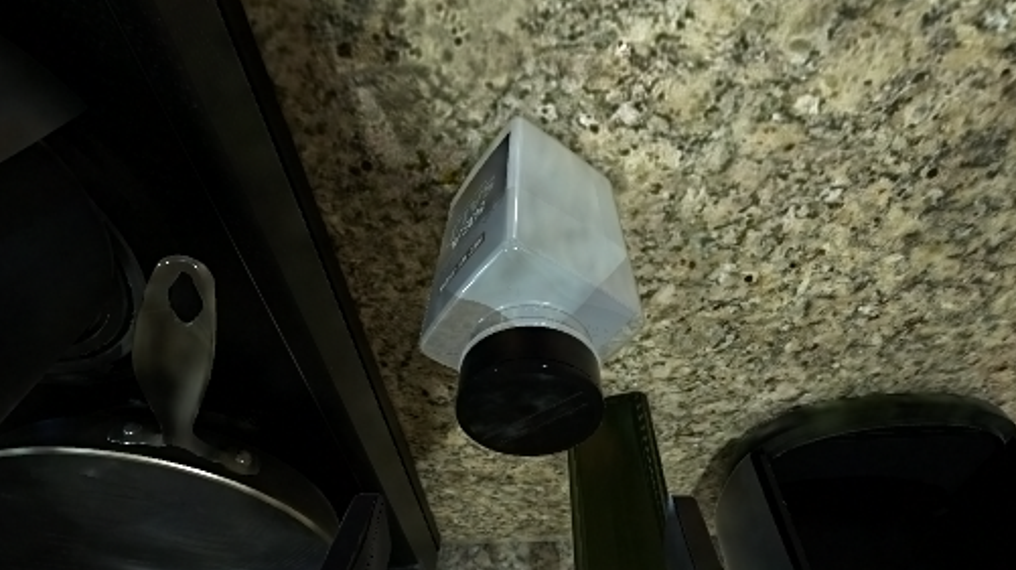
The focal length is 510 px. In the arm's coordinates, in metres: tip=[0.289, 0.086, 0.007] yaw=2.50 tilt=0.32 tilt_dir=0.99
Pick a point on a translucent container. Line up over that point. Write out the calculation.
Translucent container: pixel (522, 203)
Spot straight below the gripper: (528, 390)
Gap right in the picture ≈ -0.002 m
Gap up in the picture ≈ 0.032 m
Picture right, in the arm's axes = (cos(yaw), sin(yaw)) = (cos(2.50), sin(2.50)) = (-0.801, 0.598)
Picture up, in the arm's axes = (-sin(yaw), cos(yaw)) = (-0.598, -0.801)
Move = gap right × picture right + gap up × picture up = -0.002 × (-0.801, 0.598) + 0.032 × (-0.598, -0.801) = (-0.018, -0.027) m
Target = tip + move = (0.289, 0.086) + (-0.018, -0.027) = (0.271, 0.059) m
Distance to move = √((-0.018)² + (-0.027)²) = 0.032 m
Lined up before the move (within 0.02 m)? 0.032 ≥ 0.02, so no
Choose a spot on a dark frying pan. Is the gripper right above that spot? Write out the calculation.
Dark frying pan: pixel (167, 512)
Spot straight below the gripper: (528, 390)
Gap right in the picture ≈ -0.305 m
Gap up in the picture ≈ -0.274 m
Picture right, in the arm's axes = (cos(yaw), sin(yaw)) = (cos(2.50), sin(2.50)) = (-0.801, 0.598)
Picture up, in the arm's axes = (-sin(yaw), cos(yaw)) = (-0.598, -0.801)
Move = gap right × picture right + gap up × picture up = -0.305 × (-0.801, 0.598) + (-0.274) × (-0.598, -0.801) = (0.408, 0.037) m
Target = tip + move = (0.289, 0.086) + (0.408, 0.037) = (0.697, 0.123) m
Distance to move = √(0.408² + 0.037²) = 0.410 m
Lined up (within 0.02 m)? 0.410 ≥ 0.02, so no
